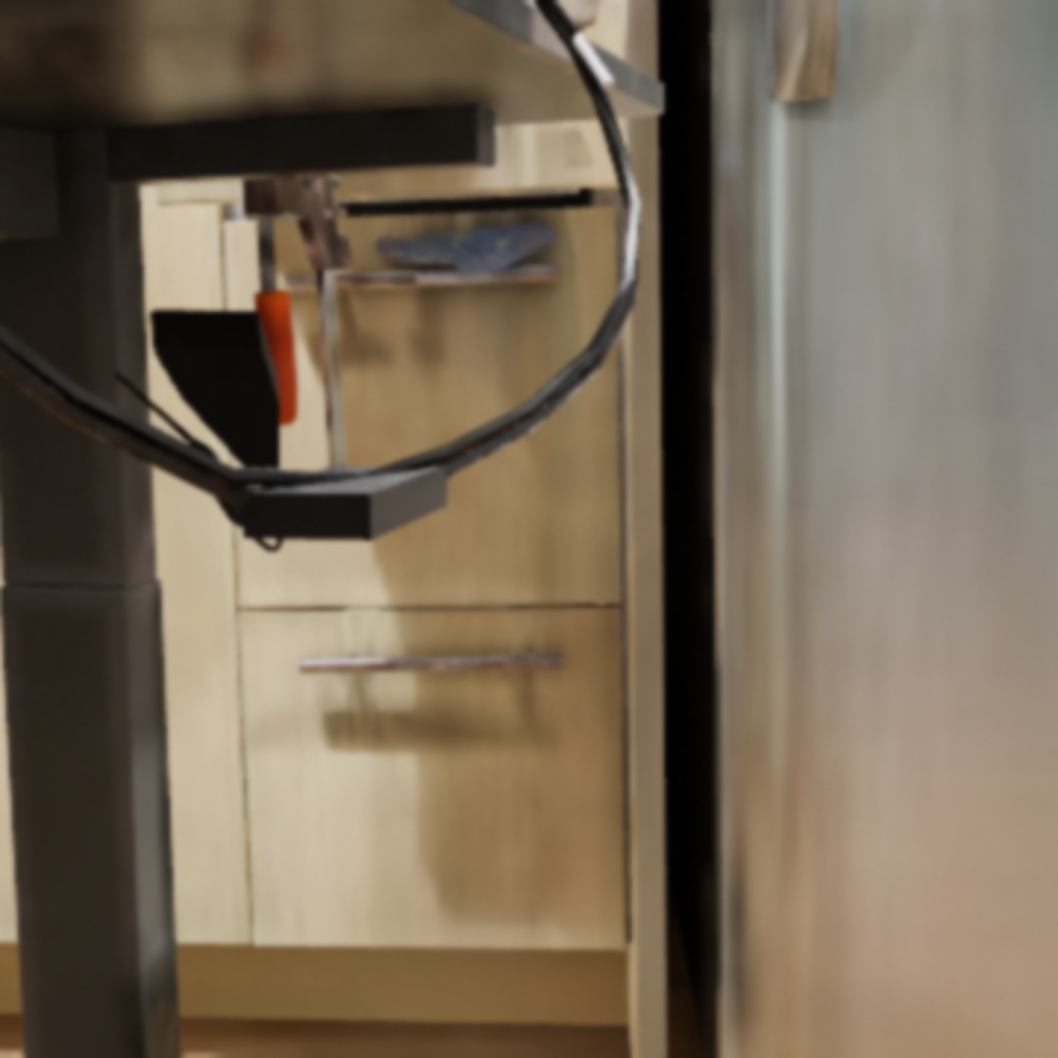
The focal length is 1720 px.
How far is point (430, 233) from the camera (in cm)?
131.2
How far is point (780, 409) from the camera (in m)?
1.122
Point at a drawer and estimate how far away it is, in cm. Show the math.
Location: (498, 809)
Edge pixels: (247, 777), (623, 777)
Size in pixels = 623 - 247 = 376 px
Real size ≈ 29.8 cm
Distance = focal length · real size / size in pixels = 1720 · 29.8 / 376 = 136.3 cm
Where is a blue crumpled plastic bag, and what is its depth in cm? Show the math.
Location: (477, 257)
Edge pixels: (394, 260), (549, 243)
Size in pixels = √((549 - 394)² + (260 - 243)²) = 156 px
Real size ≈ 11.6 cm
Distance = focal length · real size / size in pixels = 1720 · 11.6 / 156 = 127.9 cm
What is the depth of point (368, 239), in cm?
131.8
